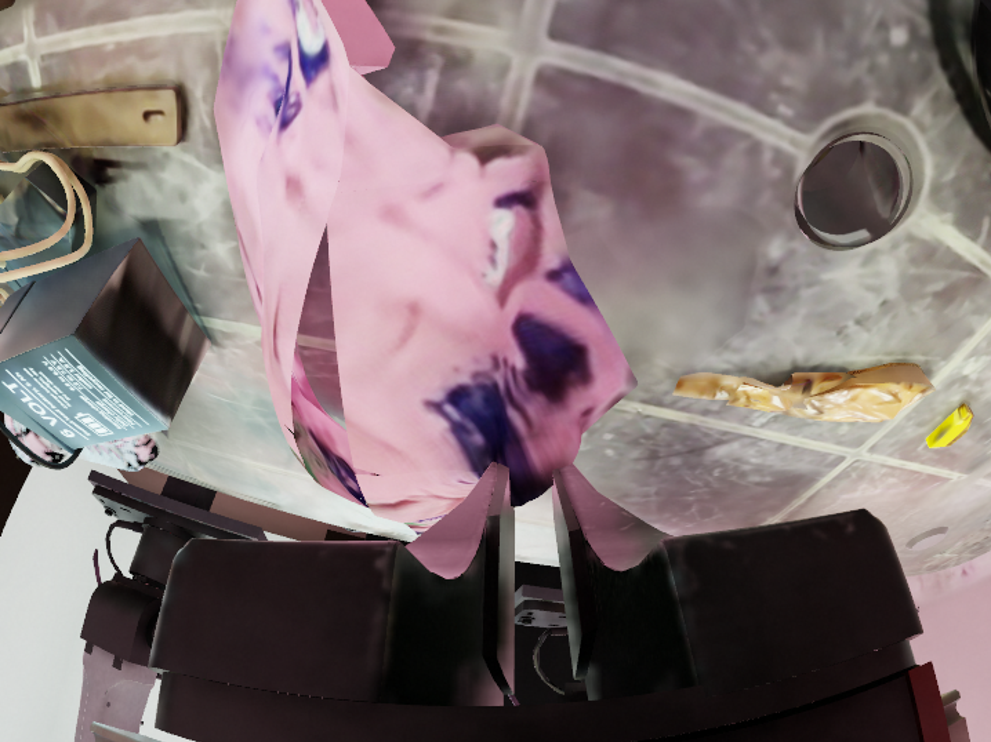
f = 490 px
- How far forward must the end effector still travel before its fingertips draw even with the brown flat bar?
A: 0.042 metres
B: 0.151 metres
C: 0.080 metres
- C
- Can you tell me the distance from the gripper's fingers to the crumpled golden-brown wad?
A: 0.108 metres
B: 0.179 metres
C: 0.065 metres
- B
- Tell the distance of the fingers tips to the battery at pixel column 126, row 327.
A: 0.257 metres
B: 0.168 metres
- B
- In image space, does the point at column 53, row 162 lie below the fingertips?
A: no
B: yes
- A
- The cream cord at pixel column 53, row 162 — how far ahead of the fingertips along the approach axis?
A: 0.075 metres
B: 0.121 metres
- A
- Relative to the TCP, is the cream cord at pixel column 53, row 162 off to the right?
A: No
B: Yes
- A
